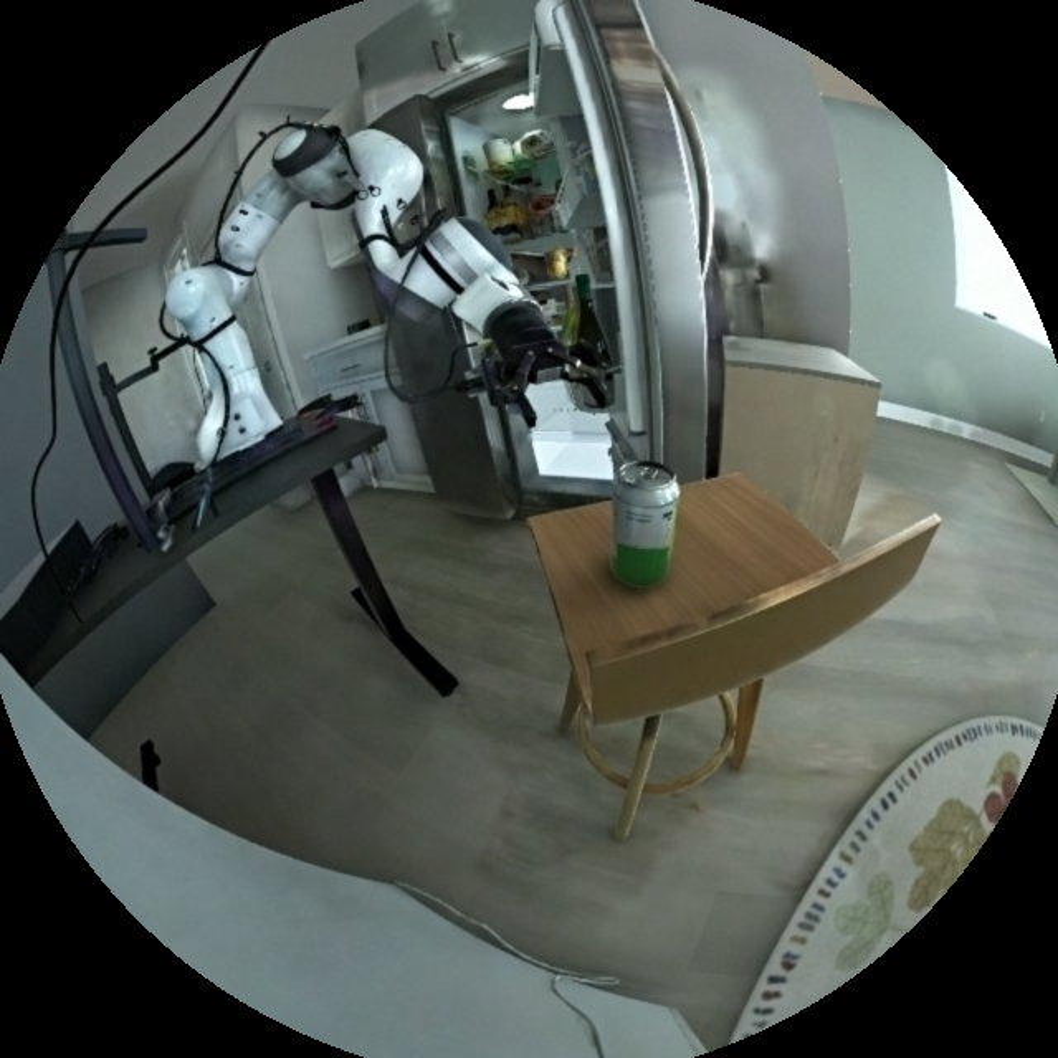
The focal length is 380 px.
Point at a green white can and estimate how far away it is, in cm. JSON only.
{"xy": [653, 495], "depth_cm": 32.4}
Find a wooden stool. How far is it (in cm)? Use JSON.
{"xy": [690, 642], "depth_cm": 18.5}
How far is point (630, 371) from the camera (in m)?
0.658
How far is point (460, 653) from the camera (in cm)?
109.1
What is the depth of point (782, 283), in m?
1.101
